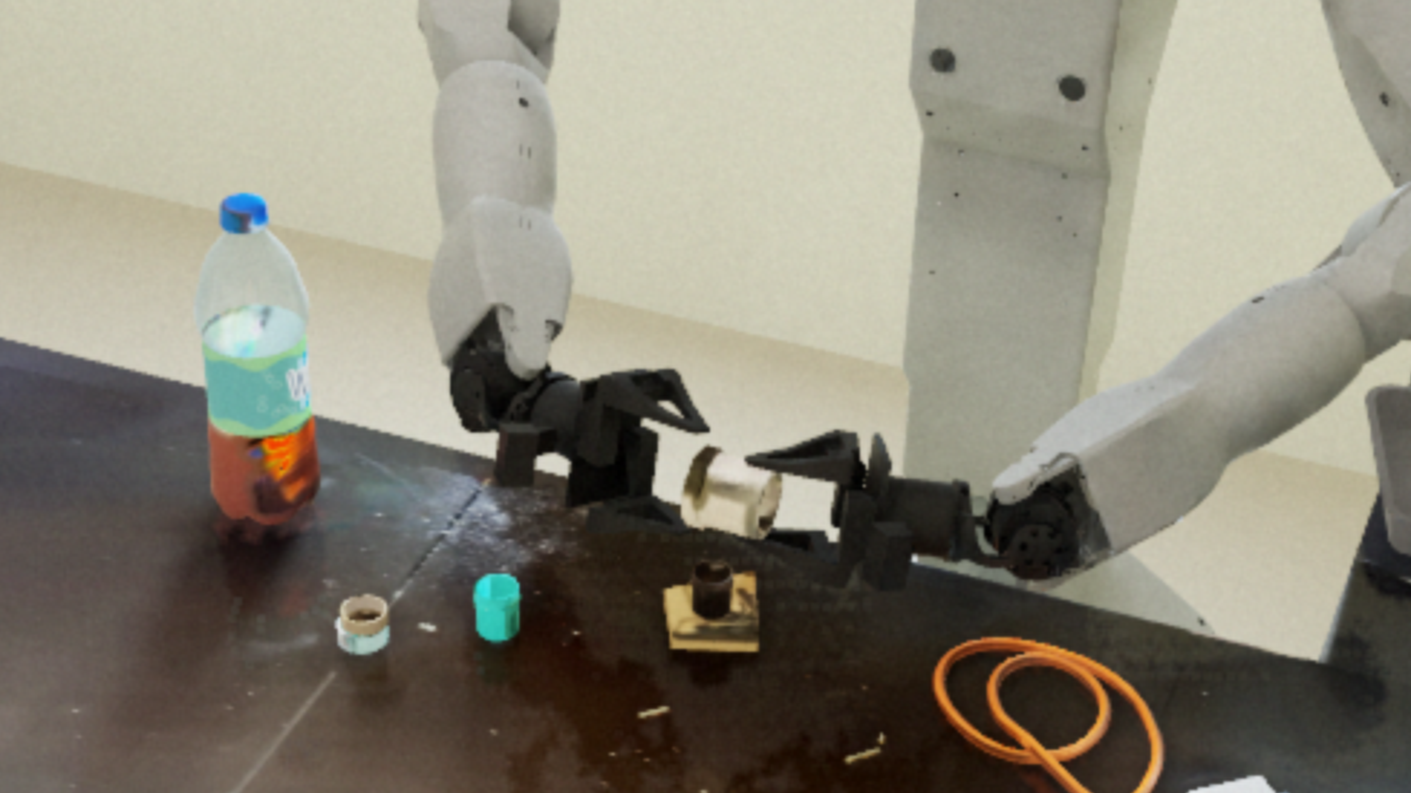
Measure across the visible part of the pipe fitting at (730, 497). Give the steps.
Real size ≈ 5.5 cm
Opposite edges: (719, 530), (743, 459)
Apparent size = sqrt((743 - 719)^2 + (530 - 459)^2) = 75 px
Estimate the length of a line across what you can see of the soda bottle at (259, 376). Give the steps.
Real size ≈ 7.9 cm
Opposite edges: (204, 380), (308, 373)
Apparent size = sqrt((308 - 204)^2 + (380 - 373)^2) = 104 px
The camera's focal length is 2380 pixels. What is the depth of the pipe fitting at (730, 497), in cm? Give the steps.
Distance from the camera = focal length * real size / apparent size = 2380 * 5.5 / 75 = 174.5 cm
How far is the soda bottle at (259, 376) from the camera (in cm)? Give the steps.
Distance from the camera = focal length * real size / apparent size = 2380 * 7.9 / 104 = 180.8 cm
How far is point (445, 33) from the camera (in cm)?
204.7
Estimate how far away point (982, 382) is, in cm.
236.7
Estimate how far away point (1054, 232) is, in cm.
224.7
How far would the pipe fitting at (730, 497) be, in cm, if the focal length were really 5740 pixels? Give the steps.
Distance from the camera = focal length * real size / apparent size = 5740 * 5.5 / 75 = 420.9 cm
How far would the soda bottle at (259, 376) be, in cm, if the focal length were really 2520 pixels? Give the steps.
Distance from the camera = focal length * real size / apparent size = 2520 * 7.9 / 104 = 191.4 cm
